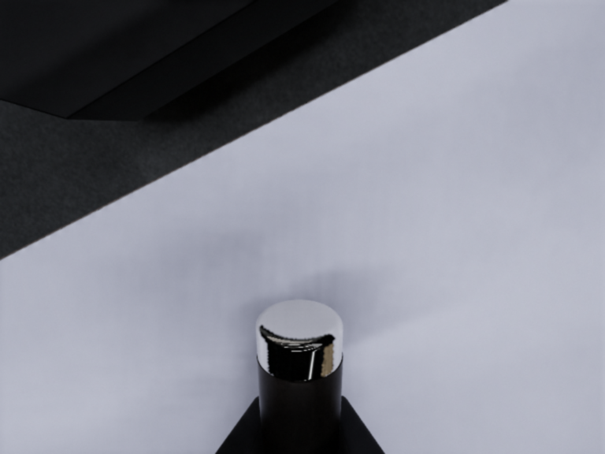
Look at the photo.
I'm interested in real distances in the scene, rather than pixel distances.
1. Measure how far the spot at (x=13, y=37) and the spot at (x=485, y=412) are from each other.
Approximately 23.8 in.
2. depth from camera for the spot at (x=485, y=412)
It's 5.1 in away.
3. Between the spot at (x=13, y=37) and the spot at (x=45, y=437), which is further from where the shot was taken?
The spot at (x=13, y=37) is farther.
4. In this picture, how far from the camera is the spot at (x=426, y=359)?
It's about 4.8 in away.
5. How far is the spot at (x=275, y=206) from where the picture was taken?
It's 4.2 in away.
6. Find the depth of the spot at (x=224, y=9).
17.0 in or so.
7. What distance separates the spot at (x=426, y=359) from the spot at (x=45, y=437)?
Roughly 5.5 in in a straight line.
